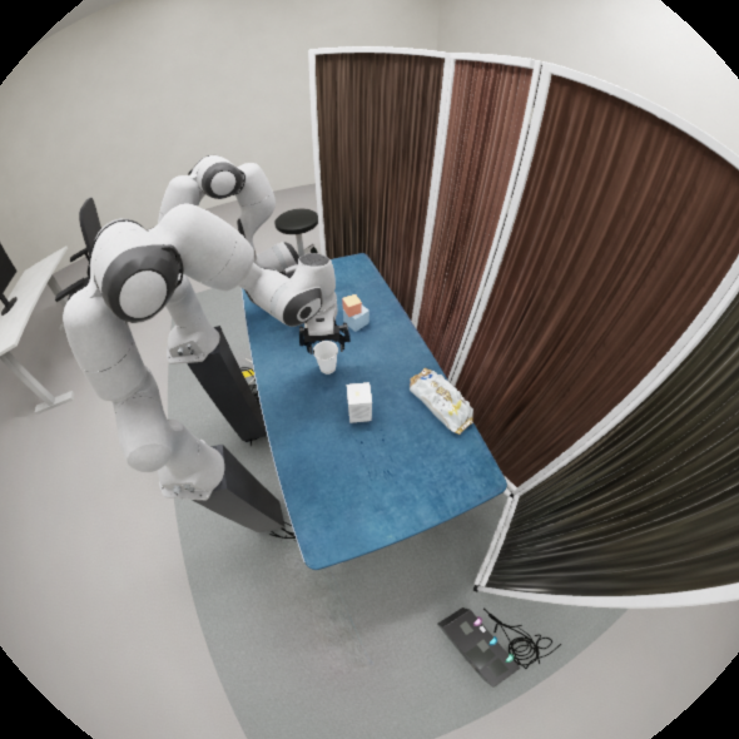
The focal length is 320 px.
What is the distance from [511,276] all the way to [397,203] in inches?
28.56

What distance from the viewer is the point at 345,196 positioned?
133.5cm

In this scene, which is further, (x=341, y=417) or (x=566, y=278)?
(x=341, y=417)

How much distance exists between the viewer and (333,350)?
997 mm

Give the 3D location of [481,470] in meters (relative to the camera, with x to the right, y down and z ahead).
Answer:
(0.314, 0.284, 0.833)

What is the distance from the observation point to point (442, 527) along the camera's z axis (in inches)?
55.37

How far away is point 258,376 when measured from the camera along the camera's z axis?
3.302ft

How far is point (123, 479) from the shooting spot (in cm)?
144.7

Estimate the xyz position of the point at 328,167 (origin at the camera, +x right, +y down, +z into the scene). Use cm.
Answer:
(-18.3, -90.1, 122.7)

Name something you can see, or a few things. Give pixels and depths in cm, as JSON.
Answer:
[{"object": "white box", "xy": [357, 413], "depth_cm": 87.7}]

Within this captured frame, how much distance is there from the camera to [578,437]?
37.73 inches

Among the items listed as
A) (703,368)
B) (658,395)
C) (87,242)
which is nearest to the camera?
(703,368)

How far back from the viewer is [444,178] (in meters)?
1.134

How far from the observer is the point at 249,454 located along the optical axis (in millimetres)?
1612

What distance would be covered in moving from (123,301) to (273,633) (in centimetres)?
150.7

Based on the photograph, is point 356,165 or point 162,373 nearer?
point 356,165

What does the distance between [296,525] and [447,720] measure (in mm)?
1332

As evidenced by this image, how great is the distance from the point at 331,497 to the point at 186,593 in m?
1.172
